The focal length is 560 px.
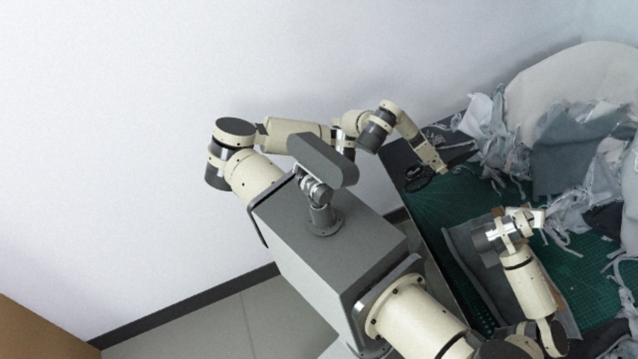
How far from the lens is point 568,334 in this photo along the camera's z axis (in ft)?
4.52

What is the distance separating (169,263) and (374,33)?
4.081 feet

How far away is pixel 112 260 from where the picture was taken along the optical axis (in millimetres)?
2177

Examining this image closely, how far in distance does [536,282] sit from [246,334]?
158.8 centimetres

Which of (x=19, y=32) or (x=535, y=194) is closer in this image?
(x=19, y=32)

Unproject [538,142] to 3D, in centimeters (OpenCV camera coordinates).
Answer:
(64.1, -10.9, 164.4)

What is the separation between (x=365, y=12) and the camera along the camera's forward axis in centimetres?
167.8

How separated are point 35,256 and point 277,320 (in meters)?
1.00

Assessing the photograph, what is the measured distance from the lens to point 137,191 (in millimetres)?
1945

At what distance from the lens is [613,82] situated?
164.9 cm

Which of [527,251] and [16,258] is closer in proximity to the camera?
[527,251]

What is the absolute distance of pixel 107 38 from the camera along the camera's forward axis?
149.4 cm

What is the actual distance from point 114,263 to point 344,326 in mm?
1344

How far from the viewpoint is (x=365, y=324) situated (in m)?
1.06

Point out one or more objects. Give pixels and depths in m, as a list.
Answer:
- black fabric scrap (608, 214): 1.481 m
- green cutting mat (452, 203): 1.678 m

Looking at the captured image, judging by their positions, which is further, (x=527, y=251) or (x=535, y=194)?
(x=535, y=194)

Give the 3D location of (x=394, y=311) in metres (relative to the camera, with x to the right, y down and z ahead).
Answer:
(0.138, 0.242, 1.035)

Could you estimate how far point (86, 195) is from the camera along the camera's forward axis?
1.89 m
